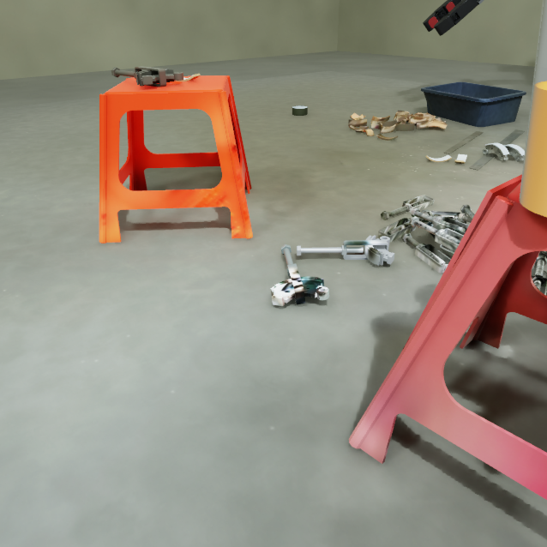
How far does the camera sit from the orange stool seen at 195,97?
[A] 77.6 centimeters
[B] 50.8 centimeters
Answer: A
For this photo, is the dark blue crate seen at 489,108 or the clamp assembly seen at 295,288 closer to the camera?
[A] the clamp assembly
[B] the dark blue crate
Answer: A
Determine the distance from the orange stool seen at 195,97 to the clamp assembly seen at 295,288.
[A] 36.9 centimeters
[B] 17.3 centimeters
Answer: A
